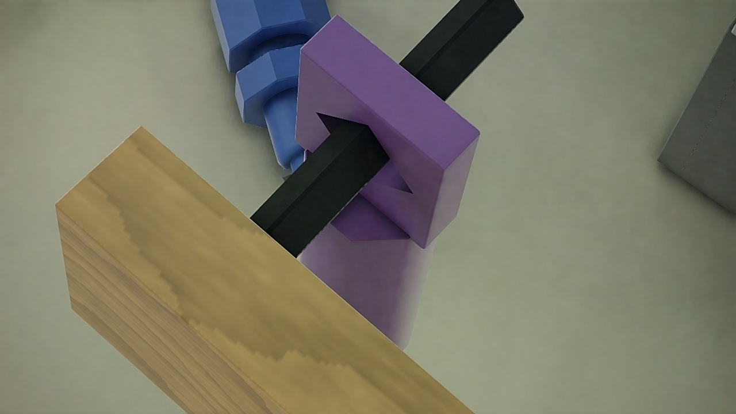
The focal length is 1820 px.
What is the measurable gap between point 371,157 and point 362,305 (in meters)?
0.04

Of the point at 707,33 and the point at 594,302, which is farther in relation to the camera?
the point at 707,33

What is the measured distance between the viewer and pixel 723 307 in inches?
14.63

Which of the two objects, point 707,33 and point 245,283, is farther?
point 707,33

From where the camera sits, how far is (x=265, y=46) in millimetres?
367

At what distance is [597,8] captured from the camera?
39.8 centimetres

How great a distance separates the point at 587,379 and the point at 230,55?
0.318 feet

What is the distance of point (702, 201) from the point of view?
1.251 ft

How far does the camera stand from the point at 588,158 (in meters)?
0.38

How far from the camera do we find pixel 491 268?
37.1cm

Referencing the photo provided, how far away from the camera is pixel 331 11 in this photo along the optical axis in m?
0.39

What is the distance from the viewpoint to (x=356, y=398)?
169 millimetres

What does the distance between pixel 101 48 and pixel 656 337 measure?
0.13 meters

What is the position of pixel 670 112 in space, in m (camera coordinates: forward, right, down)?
(0.389, 0.065, -0.020)

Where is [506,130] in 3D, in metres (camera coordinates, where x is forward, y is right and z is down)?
(0.384, 0.029, -0.016)

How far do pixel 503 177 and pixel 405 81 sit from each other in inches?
7.59

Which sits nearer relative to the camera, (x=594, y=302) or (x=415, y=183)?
(x=415, y=183)

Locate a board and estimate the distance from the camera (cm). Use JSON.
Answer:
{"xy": [122, 225], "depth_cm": 17.4}
